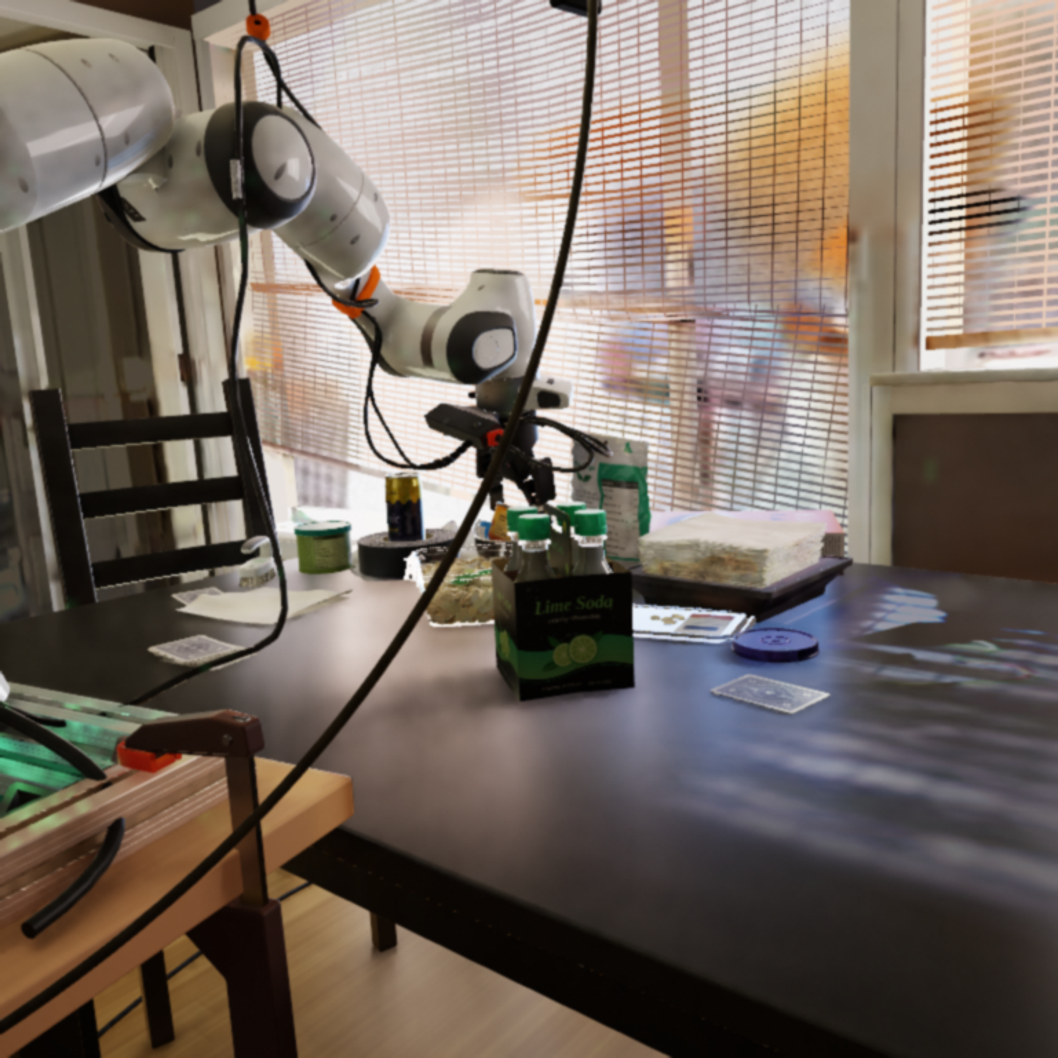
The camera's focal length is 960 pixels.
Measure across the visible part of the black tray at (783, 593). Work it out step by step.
True span ≈ 22.8 cm
Edges: (642, 595), (824, 587)
Span in pixels = √((824 - 642)² + (595 - 587)²) = 182 px
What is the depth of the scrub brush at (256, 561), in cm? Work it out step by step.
True span ≈ 7.6 cm
Edges: (256, 536), (256, 586)
Span in pixels = 586 - 536 = 50 px
Distance from the camera = focal length × true span / span in pixels = 960 × 7.6 / 50 = 145.9 cm
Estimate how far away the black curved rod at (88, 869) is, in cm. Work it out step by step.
True span ≈ 7.6 cm
Edges: (28, 937), (125, 829)
Span in pixels = √((125 - 28)² + (937 - 829)²) = 145 px
Distance from the camera = focal length × true span / span in pixels = 960 × 7.6 / 145 = 50.3 cm
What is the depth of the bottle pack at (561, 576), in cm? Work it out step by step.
True span ≈ 17.2 cm
Edges: (558, 508), (567, 694)
Span in pixels = √((567 - 558)² + (694 - 508)²) = 186 px
Distance from the camera = focal length × true span / span in pixels = 960 × 17.2 / 186 = 88.8 cm
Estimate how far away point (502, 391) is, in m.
1.238
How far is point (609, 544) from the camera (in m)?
1.302
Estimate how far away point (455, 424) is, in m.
1.229
